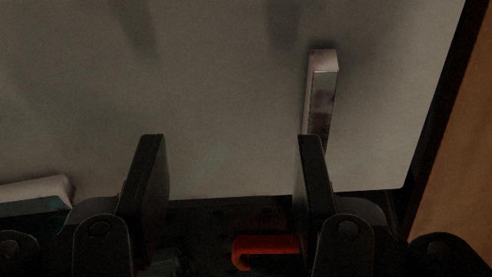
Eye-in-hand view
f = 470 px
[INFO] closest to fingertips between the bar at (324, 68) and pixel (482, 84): the bar at (324, 68)
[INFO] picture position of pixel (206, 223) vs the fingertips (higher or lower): lower
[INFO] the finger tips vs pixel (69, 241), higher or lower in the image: higher
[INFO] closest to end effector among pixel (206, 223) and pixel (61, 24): pixel (61, 24)
